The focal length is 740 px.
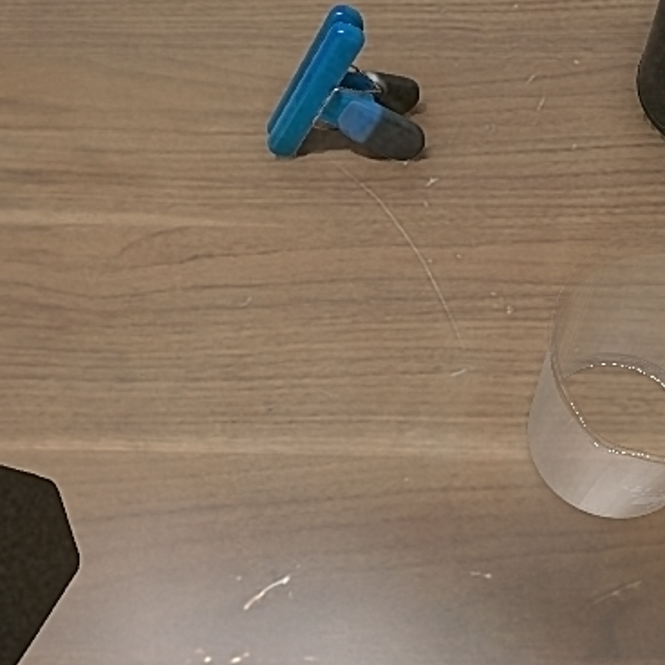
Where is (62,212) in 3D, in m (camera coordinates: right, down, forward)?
(-0.119, -0.051, 0.375)

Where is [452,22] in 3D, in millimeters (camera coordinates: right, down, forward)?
(63, -151, 389)

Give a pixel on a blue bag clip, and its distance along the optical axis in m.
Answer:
(367, 120), 0.338 m

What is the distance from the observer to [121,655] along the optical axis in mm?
285

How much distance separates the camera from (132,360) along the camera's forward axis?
1.106 feet

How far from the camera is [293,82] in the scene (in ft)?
1.115

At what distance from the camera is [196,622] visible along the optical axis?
0.285 metres

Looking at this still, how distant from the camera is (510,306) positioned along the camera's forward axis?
0.320m

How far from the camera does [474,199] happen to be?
34.5 cm

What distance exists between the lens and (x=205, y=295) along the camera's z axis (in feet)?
1.133

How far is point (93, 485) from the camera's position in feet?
1.036
